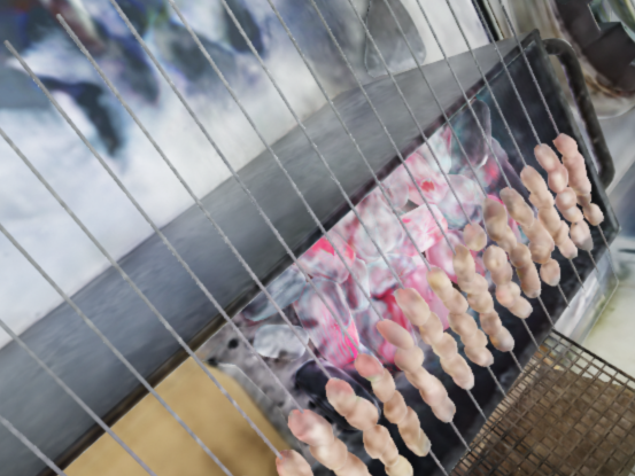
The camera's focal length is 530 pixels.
The distance separating the wire grill basket at pixel x=548, y=411 and the spot at pixel x=91, y=18 is roughly 633 millimetres.
The meat skewer at pixel x=540, y=186 and the spot at pixel x=191, y=305 sit about 252 millimetres from each other.
Out of the meat skewer at pixel x=540, y=186 and the wire grill basket at pixel x=548, y=411, closest to the camera is the meat skewer.
